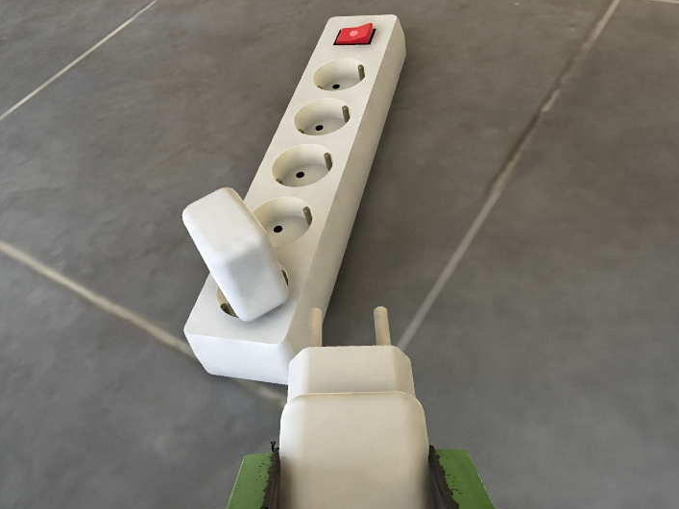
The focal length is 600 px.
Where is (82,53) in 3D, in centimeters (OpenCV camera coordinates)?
(-23.4, -18.3, 54.7)

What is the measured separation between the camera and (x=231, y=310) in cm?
30.4

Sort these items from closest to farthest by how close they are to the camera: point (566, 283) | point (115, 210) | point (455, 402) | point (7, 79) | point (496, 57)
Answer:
point (455, 402), point (566, 283), point (115, 210), point (496, 57), point (7, 79)

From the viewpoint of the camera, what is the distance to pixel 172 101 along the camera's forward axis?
18.59 inches

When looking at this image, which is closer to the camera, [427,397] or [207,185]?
[427,397]

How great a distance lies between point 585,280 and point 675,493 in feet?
0.349

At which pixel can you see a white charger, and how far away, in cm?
(256,279), 26.0 cm

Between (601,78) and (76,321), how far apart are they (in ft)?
1.206

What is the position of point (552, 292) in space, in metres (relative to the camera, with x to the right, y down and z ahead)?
(0.108, 0.019, 0.304)

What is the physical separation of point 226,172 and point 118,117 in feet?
0.415

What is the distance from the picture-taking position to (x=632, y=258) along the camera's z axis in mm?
309

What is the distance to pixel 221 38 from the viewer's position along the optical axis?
522 mm

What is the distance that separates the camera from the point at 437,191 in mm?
362

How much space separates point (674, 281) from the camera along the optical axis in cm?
29.6

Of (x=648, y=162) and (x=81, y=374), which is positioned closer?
(x=81, y=374)

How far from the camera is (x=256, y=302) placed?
0.269m

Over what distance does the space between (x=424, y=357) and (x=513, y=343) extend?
43mm

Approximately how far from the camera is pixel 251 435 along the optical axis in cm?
28.1
